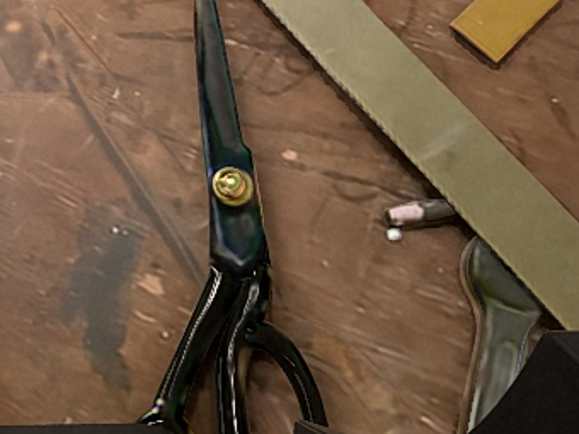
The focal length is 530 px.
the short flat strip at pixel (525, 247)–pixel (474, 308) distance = 33 millimeters
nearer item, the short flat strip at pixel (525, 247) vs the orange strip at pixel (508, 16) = The short flat strip
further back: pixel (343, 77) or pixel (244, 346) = Pixel (343, 77)
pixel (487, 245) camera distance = 241 millimeters
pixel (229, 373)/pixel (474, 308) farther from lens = Pixel (474, 308)
